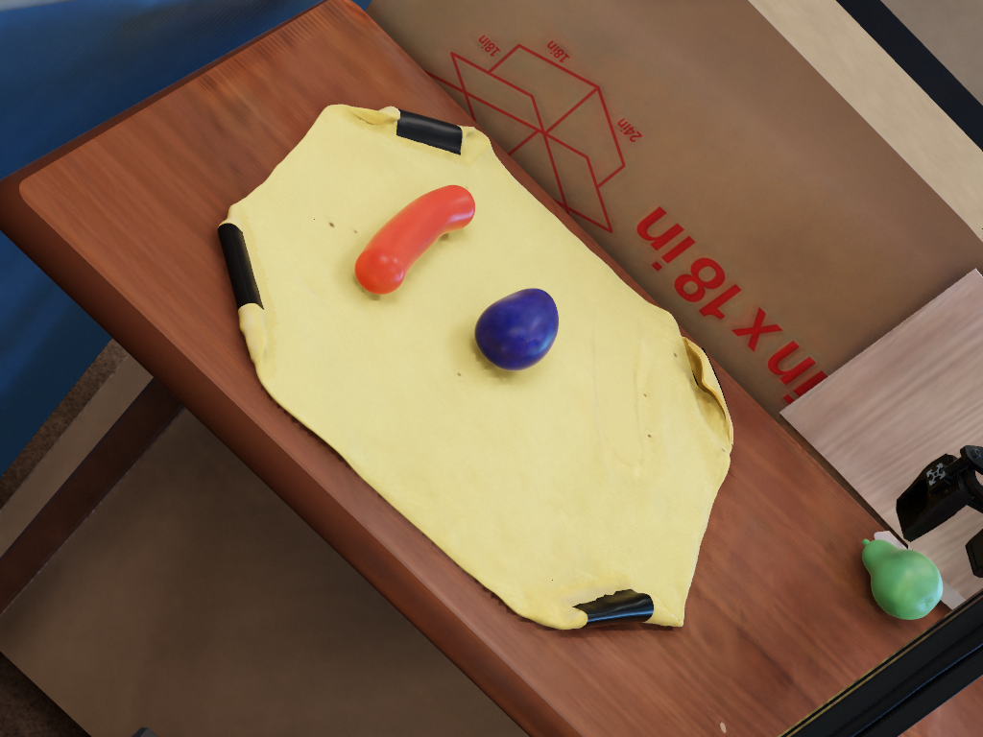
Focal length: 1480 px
- the green toy at (911, 590) real width: 0.04 m
- the green toy at (911, 590) distance from lens: 0.85 m
- true distance the green toy at (911, 590) to the blue egg at (524, 342): 0.28 m
